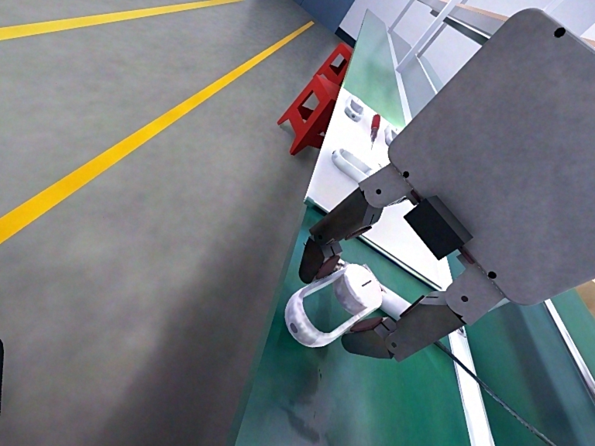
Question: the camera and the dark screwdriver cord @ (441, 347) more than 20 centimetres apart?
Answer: Yes

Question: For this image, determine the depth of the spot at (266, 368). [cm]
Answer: 31.9 centimetres

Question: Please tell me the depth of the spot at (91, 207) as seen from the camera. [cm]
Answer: 113.7 centimetres

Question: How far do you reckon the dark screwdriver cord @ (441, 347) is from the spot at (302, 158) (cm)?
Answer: 188.4 centimetres

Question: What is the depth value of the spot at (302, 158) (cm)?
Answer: 223.8 centimetres

